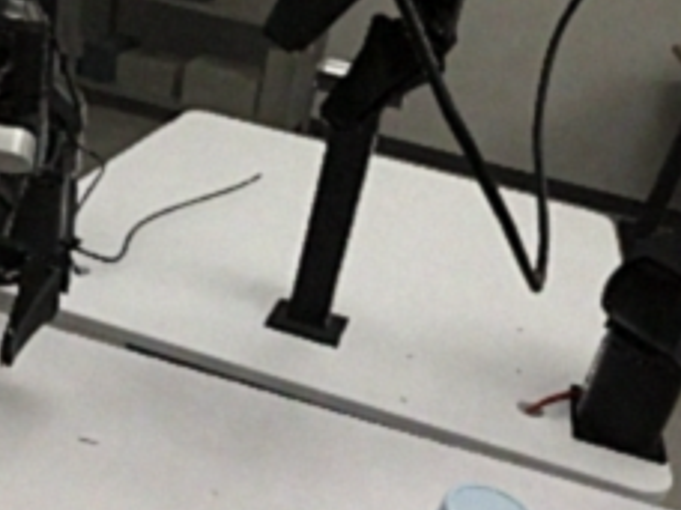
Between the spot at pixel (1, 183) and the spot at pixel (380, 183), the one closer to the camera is the spot at pixel (1, 183).
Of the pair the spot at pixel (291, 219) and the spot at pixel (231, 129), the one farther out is the spot at pixel (231, 129).
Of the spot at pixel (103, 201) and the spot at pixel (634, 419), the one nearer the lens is the spot at pixel (634, 419).
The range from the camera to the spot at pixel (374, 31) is 20.7 in.
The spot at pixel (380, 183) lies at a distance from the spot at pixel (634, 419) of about 24.5 in.
